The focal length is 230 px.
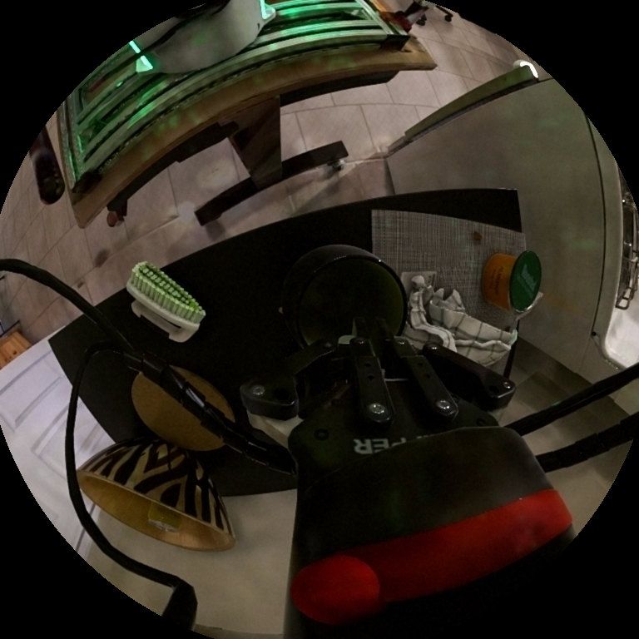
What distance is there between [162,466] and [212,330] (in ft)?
0.743

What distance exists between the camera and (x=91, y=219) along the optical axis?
0.661ft

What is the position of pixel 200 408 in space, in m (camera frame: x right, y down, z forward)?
(-0.055, 0.041, 0.092)

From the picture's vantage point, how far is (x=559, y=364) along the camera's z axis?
45.0 centimetres

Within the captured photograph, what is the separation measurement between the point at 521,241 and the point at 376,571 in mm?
467

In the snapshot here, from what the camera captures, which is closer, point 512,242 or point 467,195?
point 467,195

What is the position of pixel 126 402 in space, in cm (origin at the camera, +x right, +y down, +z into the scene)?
(-33.8, 14.4, 28.7)

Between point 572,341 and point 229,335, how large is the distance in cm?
65.3

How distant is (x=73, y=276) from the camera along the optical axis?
2.540 ft

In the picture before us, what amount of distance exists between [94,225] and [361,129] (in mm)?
1403

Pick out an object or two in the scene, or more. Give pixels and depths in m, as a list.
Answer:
- bowl (155, 464): 0.230 m
- green round lid (531, 269): 0.225 m
- green white brush (151, 287): 0.200 m

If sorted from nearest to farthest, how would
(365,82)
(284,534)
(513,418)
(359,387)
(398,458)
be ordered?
(398,458) → (359,387) → (365,82) → (284,534) → (513,418)

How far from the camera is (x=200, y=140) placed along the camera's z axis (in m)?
0.236

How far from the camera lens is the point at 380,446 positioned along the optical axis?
64mm

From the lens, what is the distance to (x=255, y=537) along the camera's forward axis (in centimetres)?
31.2

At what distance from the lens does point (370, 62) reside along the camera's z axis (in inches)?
6.78

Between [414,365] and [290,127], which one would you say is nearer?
[414,365]

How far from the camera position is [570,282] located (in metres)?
0.265
